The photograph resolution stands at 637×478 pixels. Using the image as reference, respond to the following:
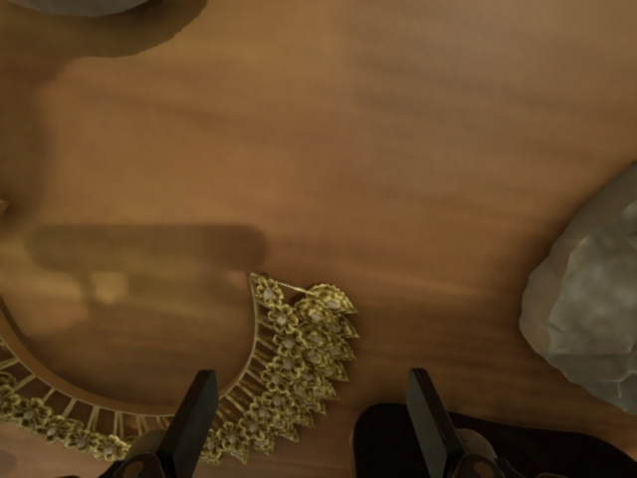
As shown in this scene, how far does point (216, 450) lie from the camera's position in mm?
223

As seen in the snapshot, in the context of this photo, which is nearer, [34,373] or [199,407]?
[199,407]

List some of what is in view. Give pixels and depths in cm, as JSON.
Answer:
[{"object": "ornate gold jewelry", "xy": [295, 391], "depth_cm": 21.0}]

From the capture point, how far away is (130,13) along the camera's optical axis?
113mm

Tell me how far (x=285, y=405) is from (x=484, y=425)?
16.1cm

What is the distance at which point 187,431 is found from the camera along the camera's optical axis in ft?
0.329

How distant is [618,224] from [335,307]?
0.516 feet

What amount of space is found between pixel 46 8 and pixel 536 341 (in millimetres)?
284

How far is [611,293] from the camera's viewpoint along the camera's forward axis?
0.156m

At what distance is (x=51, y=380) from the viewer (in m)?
0.207

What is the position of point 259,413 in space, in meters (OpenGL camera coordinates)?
(-0.043, -0.126, -0.205)

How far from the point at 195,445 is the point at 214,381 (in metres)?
0.024

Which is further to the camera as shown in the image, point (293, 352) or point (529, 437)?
point (529, 437)

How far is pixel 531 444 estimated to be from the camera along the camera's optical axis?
0.224m

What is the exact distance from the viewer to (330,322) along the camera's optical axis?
18.0 cm

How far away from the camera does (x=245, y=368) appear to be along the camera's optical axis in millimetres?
200

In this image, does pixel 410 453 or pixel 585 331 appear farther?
pixel 410 453

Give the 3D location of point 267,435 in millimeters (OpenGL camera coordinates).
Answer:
(-40, -155, -225)
